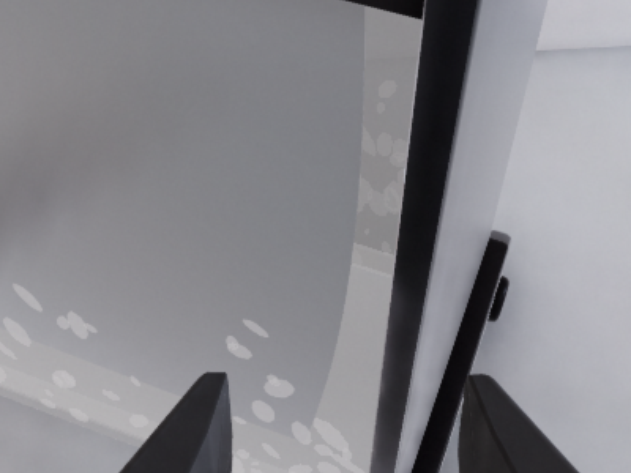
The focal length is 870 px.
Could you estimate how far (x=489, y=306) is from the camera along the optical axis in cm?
22.1

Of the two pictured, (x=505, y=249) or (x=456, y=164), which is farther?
(x=505, y=249)

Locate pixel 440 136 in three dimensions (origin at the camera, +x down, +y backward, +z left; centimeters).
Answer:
(-0.9, -8.1, -1.2)

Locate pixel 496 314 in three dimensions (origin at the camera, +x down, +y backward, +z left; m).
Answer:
(0.021, -0.230, -0.048)

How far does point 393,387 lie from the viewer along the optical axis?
121 mm

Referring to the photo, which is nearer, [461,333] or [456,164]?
[456,164]

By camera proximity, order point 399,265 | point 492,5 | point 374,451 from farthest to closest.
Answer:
point 374,451 > point 399,265 > point 492,5

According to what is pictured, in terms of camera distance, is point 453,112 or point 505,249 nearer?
point 453,112

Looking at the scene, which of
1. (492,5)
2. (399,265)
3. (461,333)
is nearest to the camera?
(492,5)

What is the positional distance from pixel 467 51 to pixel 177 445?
0.05 m

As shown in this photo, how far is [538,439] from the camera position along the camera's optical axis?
9.0 centimetres

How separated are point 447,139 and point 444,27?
1.3 centimetres

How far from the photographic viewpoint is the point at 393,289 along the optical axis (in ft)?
0.34

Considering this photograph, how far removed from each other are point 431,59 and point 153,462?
47 mm

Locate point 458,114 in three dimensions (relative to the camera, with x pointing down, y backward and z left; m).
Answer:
(-0.011, -0.079, -0.013)

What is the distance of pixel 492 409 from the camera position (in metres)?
0.10

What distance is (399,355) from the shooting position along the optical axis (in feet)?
0.37

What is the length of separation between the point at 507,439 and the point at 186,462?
0.03 meters

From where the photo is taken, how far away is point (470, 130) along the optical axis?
3.60 inches

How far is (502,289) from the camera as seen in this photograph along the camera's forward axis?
0.23m

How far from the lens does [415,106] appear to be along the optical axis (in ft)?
0.26

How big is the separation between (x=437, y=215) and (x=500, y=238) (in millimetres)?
149

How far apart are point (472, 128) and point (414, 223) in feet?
0.04
